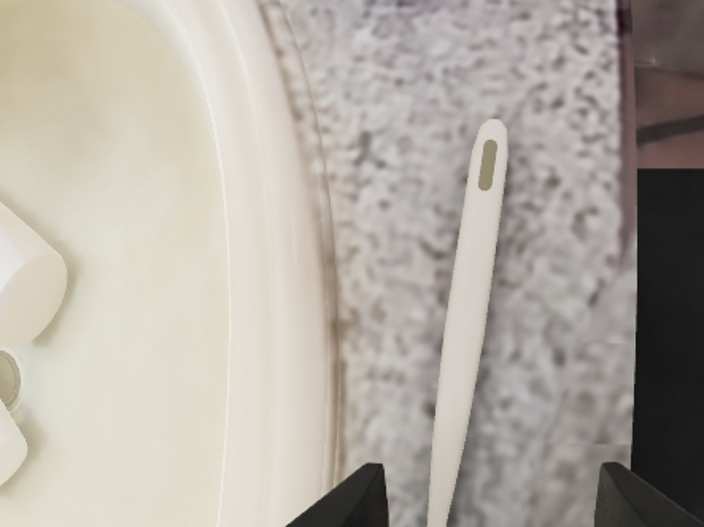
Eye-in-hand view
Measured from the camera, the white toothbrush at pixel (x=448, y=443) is 19.9 cm away.
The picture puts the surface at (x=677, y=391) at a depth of 69.0 cm.
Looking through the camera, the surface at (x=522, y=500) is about 20.0 cm away.
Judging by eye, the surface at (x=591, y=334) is 20.3 cm from the camera.
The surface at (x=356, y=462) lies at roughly 21.3 cm from the camera.
